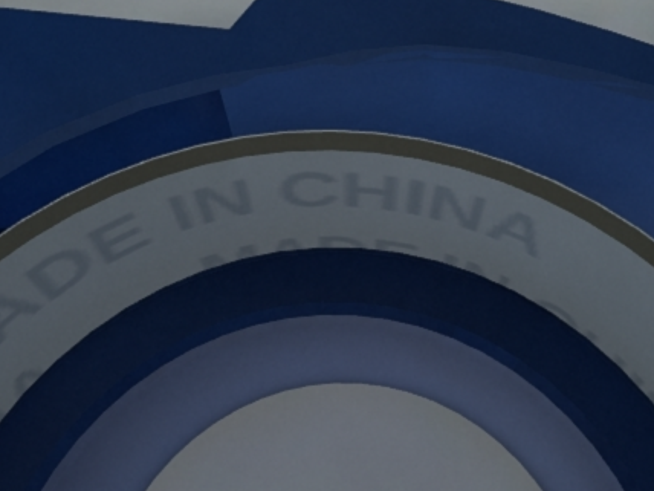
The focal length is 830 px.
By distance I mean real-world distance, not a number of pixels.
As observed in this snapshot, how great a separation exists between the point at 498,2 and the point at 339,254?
1.18 inches

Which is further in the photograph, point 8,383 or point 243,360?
point 243,360

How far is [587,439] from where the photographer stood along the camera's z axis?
77mm

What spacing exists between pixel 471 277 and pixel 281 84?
0.088 ft

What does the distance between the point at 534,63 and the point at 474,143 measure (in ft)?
0.06

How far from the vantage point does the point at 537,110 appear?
8.7 cm

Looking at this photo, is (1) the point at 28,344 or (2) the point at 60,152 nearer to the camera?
(1) the point at 28,344

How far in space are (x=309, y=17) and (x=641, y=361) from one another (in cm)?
4.6

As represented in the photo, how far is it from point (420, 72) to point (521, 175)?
0.02 m

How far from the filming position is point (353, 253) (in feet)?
0.27

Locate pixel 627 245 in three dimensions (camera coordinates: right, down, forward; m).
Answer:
(0.024, 0.000, 0.067)

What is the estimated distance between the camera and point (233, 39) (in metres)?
0.08

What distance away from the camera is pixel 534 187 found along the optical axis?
6.9 cm

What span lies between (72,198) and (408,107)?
0.04m

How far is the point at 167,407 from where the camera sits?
0.348 feet

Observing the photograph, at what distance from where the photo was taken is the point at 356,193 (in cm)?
7.8

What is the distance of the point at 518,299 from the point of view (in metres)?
0.08

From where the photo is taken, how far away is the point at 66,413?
0.08m

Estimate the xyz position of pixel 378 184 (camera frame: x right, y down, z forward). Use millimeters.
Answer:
(5, -6, 76)

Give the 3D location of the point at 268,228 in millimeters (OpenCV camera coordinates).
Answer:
(-6, -2, 85)
